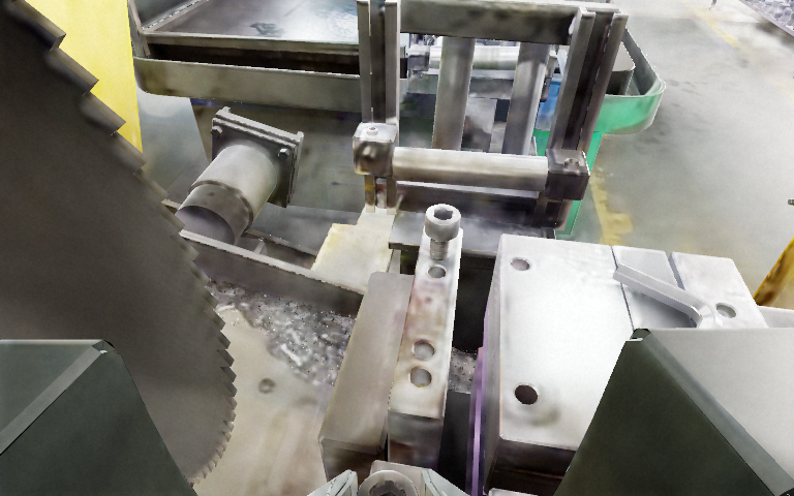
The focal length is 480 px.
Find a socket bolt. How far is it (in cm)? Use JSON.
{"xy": [437, 215], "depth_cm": 21.9}
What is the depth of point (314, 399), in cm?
56.9
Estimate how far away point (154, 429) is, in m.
0.03
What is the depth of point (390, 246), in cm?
54.7
